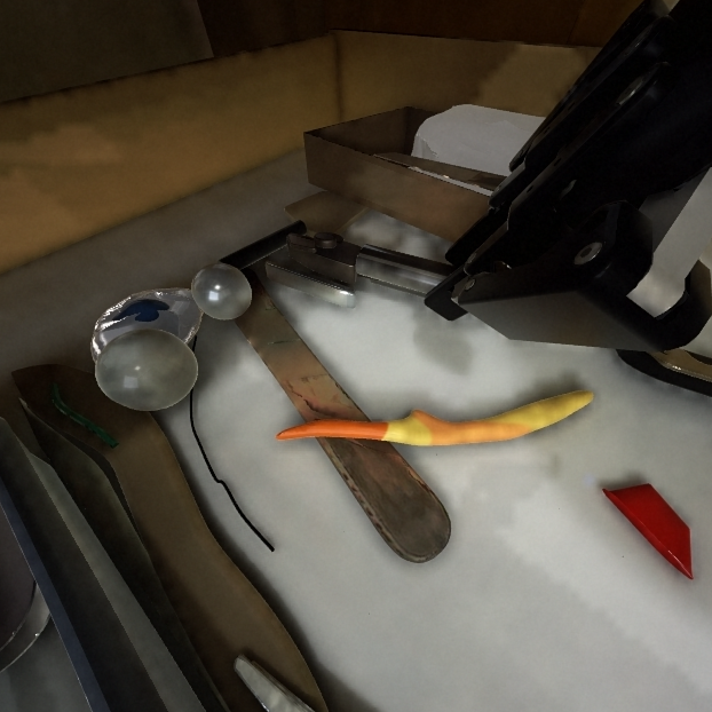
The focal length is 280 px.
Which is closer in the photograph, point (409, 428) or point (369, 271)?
point (409, 428)

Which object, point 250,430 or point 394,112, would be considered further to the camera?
point 394,112

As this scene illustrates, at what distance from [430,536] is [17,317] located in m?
0.308

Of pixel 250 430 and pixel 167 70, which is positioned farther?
pixel 167 70

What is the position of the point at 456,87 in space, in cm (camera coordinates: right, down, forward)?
(10.0, -26.7, 27.8)

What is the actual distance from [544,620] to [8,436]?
0.733 ft

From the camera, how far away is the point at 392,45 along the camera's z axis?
0.292 meters

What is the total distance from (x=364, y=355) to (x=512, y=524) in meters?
0.110

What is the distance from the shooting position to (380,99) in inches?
13.12

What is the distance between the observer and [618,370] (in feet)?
0.542

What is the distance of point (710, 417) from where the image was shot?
0.486 ft

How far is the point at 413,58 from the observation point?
287 millimetres

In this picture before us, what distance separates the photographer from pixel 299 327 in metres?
0.189

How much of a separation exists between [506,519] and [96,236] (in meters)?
0.385

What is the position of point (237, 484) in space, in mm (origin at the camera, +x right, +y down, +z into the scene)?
(-57, 62, 133)

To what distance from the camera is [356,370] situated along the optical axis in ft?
0.553

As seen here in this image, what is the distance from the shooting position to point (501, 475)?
13.4 centimetres
